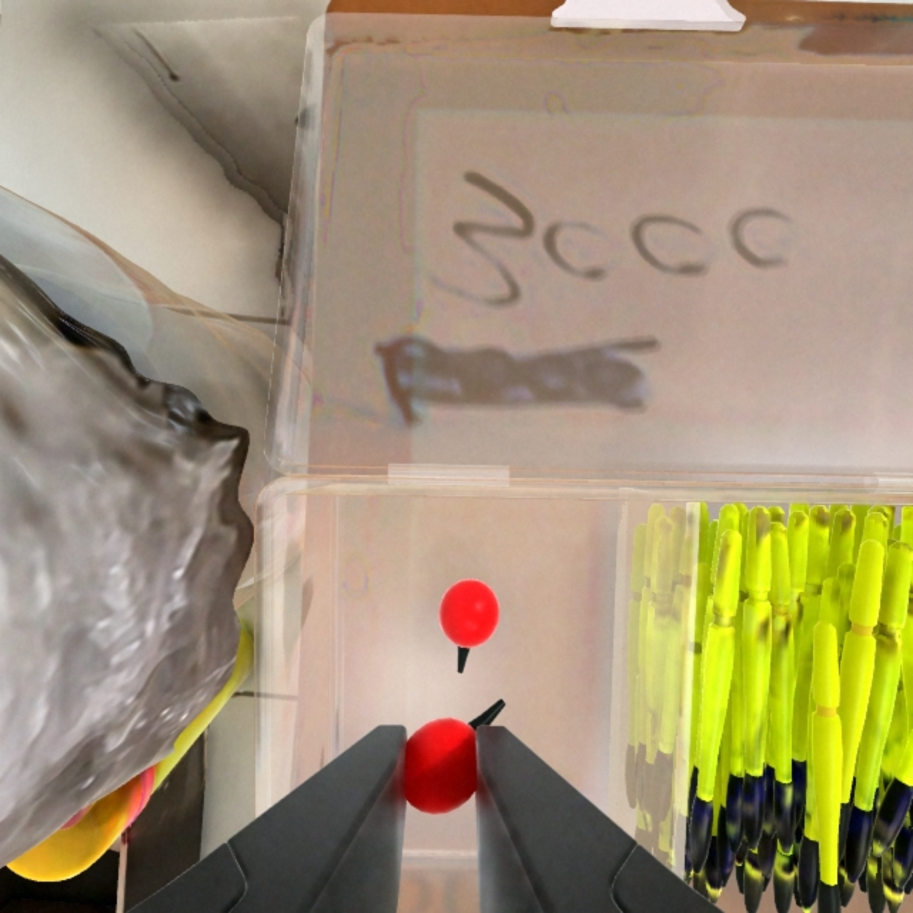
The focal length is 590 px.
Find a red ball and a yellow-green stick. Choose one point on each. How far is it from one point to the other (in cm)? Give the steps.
Red ball: pixel (450, 746), depth ≈ 7.9 cm
Yellow-green stick: pixel (756, 686), depth ≈ 9.8 cm
Gap across the image ≈ 5.0 cm
Depth gap = 9.8 - 7.9 = 1.9 cm
Straight-line distance = √(gap across the image² + depth gap²) = √(5.0² + 1.9²) = 5.3 cm
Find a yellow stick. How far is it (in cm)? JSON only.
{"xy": [828, 803], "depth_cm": 9.9}
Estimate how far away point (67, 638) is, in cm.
13.8
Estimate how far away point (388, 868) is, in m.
0.066
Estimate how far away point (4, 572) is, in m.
0.125
